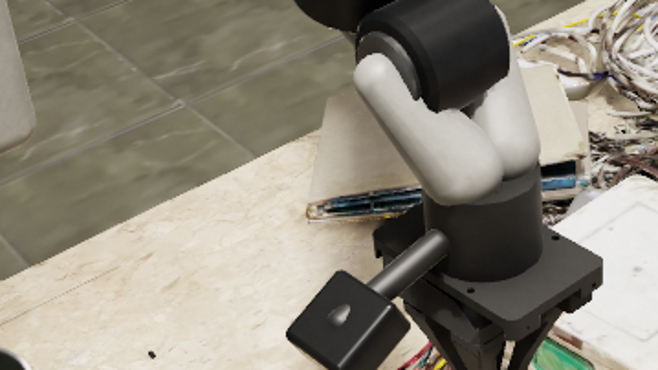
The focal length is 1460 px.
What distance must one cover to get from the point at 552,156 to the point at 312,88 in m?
1.622

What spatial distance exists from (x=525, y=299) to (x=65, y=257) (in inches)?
21.81

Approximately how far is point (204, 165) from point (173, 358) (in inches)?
58.88

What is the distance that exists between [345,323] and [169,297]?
0.449 metres

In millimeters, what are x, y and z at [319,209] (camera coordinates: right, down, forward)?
(-7, 20, 1148)

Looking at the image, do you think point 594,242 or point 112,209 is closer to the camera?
point 594,242

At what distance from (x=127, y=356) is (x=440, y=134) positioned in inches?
17.87

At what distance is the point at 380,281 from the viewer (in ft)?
2.184

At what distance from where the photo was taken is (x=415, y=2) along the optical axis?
25.76 inches

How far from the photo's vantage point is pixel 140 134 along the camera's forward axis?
2615mm

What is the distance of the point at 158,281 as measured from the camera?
3.620ft

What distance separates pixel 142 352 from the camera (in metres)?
1.037

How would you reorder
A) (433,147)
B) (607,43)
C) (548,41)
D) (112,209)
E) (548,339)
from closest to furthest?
(433,147) < (548,339) < (607,43) < (548,41) < (112,209)

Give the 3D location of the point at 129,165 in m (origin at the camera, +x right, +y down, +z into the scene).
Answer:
(-0.346, -0.033, 2.535)

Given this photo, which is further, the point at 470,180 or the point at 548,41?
the point at 548,41

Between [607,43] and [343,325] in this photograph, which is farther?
[607,43]

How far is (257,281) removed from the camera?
1.092m

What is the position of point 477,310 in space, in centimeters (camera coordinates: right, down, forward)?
(6.9, 5.9, 67.6)

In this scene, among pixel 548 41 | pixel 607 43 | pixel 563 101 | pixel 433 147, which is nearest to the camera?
pixel 433 147

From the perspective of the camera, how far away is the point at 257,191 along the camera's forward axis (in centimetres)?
118.8

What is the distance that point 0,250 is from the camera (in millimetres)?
2368

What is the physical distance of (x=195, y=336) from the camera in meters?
1.047

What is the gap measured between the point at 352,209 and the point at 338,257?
4.5 centimetres
